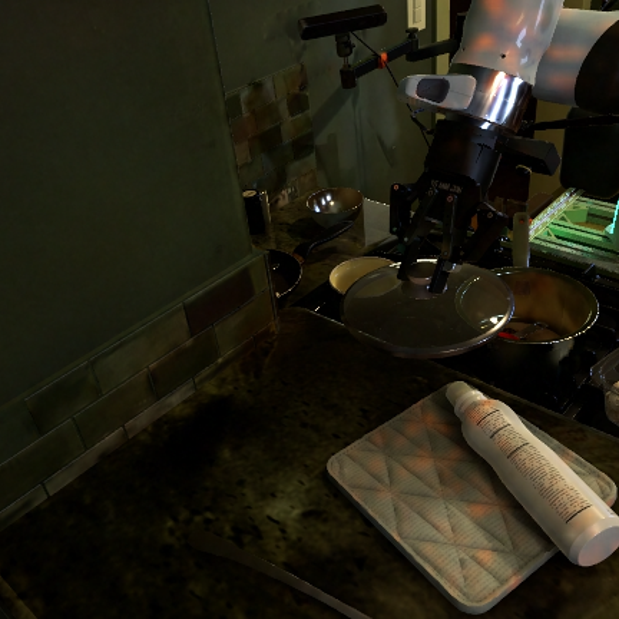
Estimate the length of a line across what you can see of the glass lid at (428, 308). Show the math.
Physical size ≈ 19.1 cm
Edge pixels: (339, 316), (514, 301)
Size in pixels = sqrt((514 - 339)^2 + (316 - 301)^2) = 176 px
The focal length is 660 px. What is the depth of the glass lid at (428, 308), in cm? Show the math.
Distance from the camera = focal length * physical size / size in pixels = 660 * 19.1 / 176 = 71.6 cm
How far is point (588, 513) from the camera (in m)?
0.512
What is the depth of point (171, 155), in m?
0.654
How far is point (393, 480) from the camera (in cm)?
62.5
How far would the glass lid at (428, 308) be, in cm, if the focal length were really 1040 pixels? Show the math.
Distance from the camera = focal length * physical size / size in pixels = 1040 * 19.1 / 176 = 112.9 cm
